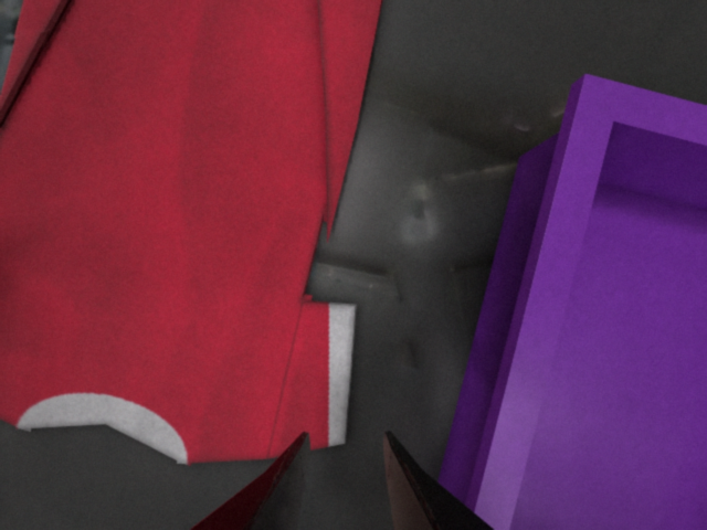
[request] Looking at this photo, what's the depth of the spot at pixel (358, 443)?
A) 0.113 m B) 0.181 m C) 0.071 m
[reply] B
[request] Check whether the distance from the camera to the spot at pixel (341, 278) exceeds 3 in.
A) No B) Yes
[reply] B
